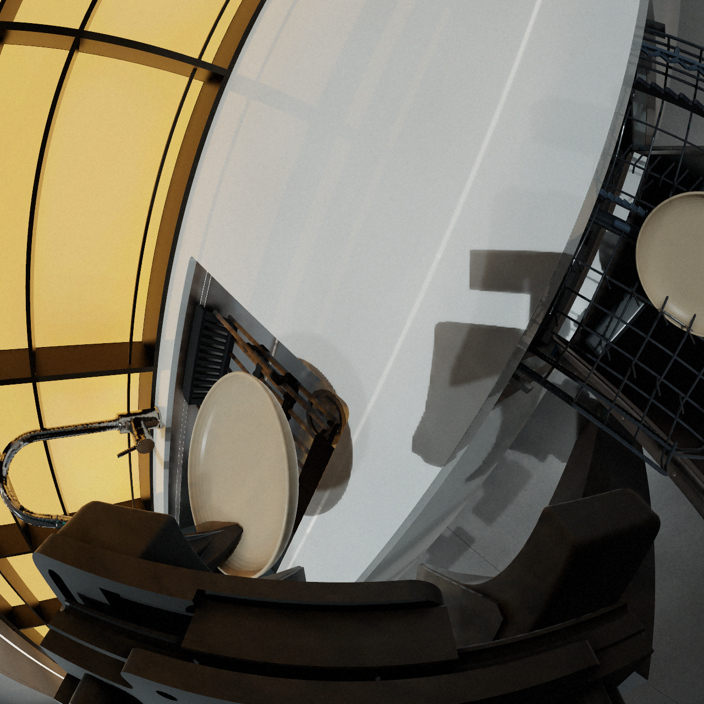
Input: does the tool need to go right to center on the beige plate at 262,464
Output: Nope.
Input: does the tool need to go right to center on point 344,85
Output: Nope.
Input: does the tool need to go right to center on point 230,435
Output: Nope.
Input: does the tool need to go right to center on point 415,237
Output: Yep.
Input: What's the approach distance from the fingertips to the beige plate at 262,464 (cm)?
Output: About 15.1 cm.
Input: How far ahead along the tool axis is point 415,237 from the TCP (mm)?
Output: Close to 164 mm.
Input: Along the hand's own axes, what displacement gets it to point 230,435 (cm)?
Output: Go 12.9 cm left, 3.9 cm down and 20.1 cm forward.
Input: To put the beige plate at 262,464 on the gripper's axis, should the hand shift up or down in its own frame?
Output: Move the gripper down.
